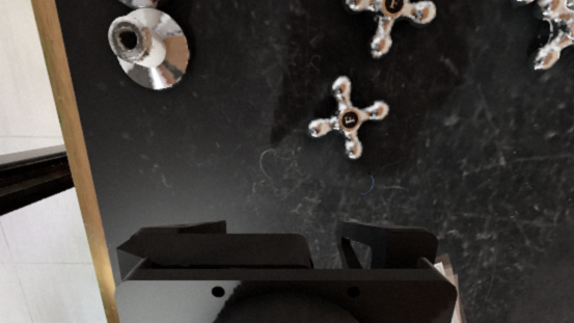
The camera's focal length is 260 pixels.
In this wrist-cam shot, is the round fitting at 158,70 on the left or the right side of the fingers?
Left.
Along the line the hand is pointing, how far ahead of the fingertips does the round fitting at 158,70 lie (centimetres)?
About 5.1 cm.
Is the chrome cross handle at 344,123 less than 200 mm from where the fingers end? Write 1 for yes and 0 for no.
1
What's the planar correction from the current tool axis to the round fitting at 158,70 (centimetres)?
9.4 cm left and 10.9 cm up.
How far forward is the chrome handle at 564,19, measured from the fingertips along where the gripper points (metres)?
About 0.044 m.
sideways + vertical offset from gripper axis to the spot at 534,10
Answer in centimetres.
18.3 cm right and 14.9 cm up.
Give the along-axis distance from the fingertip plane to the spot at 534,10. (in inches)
About 2.0 in.
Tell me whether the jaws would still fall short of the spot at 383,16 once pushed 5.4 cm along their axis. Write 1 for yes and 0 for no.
0
